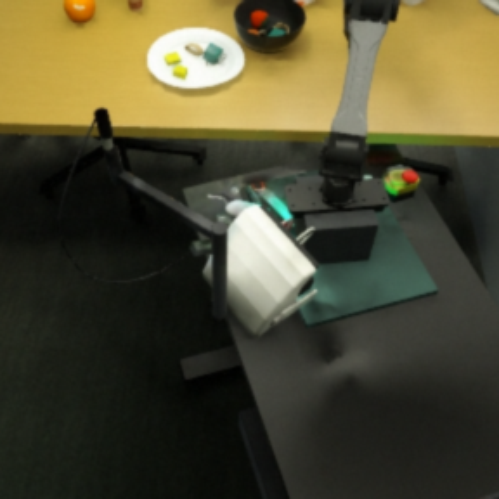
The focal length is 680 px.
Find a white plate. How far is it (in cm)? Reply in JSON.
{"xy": [198, 75], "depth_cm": 156.9}
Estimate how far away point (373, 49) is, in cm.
116.7
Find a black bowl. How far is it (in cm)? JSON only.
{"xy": [271, 44], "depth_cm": 157.3}
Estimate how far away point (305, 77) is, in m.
1.57
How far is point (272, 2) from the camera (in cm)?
166.5
